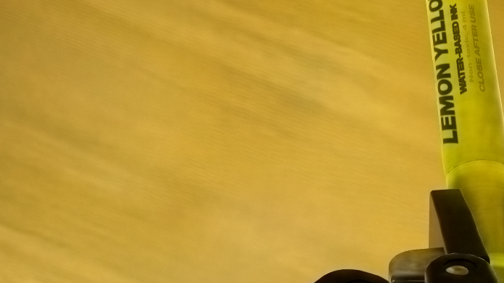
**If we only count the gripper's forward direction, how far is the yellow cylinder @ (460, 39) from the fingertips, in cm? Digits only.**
3.6

